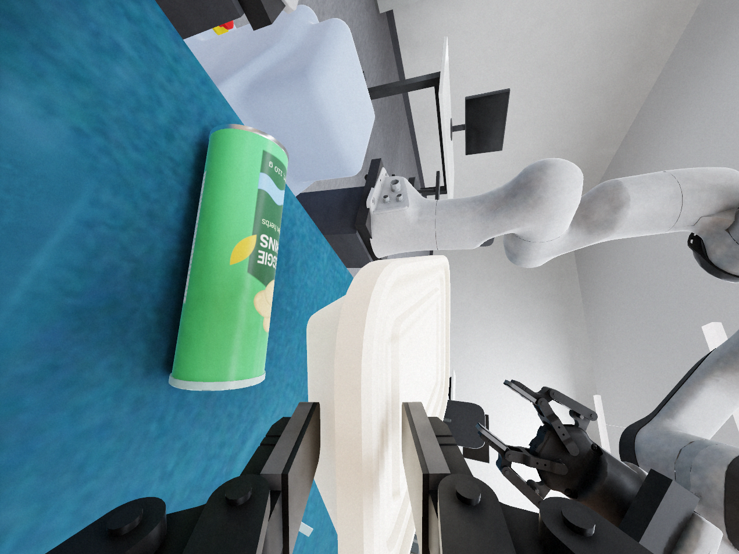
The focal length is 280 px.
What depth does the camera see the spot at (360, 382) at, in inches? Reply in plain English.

The spot at (360, 382) sits about 2.8 inches away.

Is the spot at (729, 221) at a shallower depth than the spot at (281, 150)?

No

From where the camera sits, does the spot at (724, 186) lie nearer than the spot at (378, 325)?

No

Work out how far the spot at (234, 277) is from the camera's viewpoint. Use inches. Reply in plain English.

Its depth is about 8.1 inches.

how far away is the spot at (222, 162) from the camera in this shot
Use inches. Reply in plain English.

8.5 inches or so.

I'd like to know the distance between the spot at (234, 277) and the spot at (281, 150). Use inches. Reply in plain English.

Approximately 4.7 inches.

